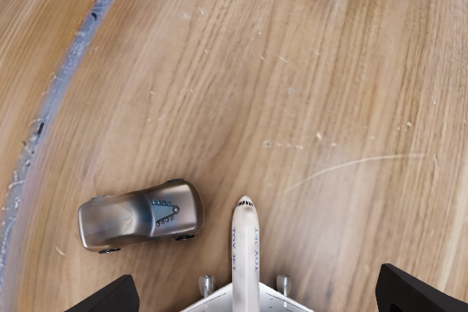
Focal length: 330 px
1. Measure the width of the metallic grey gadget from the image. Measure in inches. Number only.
1.4
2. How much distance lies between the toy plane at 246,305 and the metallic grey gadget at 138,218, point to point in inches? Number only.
3.5
